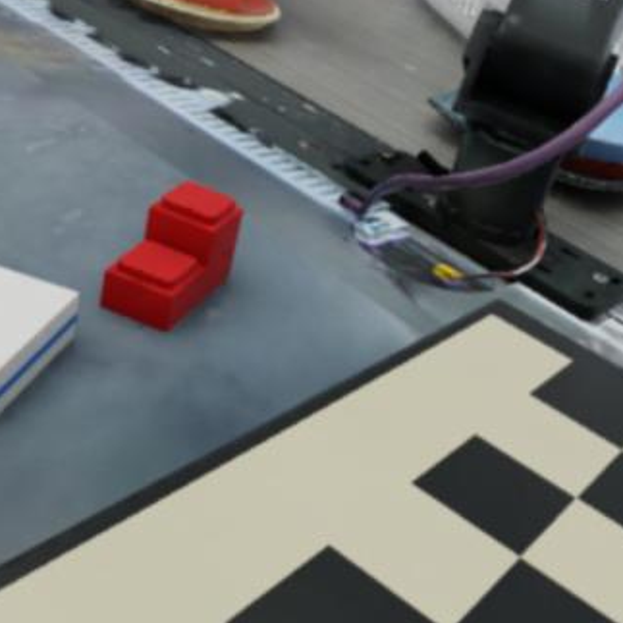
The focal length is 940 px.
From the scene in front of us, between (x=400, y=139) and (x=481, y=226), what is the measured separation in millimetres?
178

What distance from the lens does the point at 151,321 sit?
420mm

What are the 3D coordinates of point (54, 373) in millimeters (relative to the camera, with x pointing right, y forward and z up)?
(-96, 382, -24)

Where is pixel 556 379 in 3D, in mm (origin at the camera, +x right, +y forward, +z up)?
(58, 215, -16)

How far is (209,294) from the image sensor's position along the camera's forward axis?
17.92 inches

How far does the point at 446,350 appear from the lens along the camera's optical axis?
0.215 m

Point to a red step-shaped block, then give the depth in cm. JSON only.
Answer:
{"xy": [164, 288], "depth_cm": 41.4}

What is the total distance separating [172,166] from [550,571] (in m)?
0.446

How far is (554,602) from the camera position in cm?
15.3

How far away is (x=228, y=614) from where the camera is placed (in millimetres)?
138

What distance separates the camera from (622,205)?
72.0 cm

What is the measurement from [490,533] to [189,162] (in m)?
0.445

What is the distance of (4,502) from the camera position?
0.320 meters

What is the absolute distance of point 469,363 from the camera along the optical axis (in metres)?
0.212

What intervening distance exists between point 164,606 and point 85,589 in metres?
0.011
